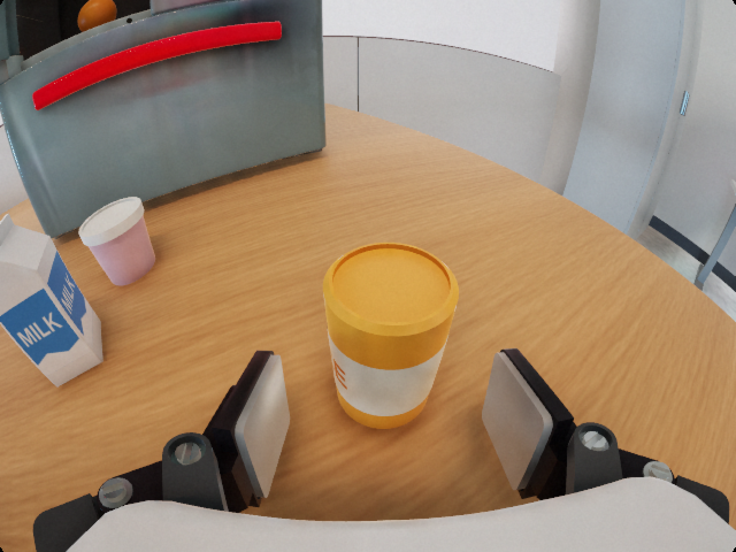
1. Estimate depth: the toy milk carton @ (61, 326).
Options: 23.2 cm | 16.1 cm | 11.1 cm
11.1 cm
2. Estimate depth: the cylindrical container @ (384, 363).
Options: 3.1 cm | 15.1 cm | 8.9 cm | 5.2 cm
8.9 cm
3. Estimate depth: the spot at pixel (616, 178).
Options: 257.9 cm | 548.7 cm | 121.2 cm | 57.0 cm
121.2 cm
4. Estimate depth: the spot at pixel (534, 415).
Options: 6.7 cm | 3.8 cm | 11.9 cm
6.7 cm
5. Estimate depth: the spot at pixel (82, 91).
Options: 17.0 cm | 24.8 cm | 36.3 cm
17.0 cm
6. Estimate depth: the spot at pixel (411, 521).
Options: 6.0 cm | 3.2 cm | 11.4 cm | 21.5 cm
3.2 cm
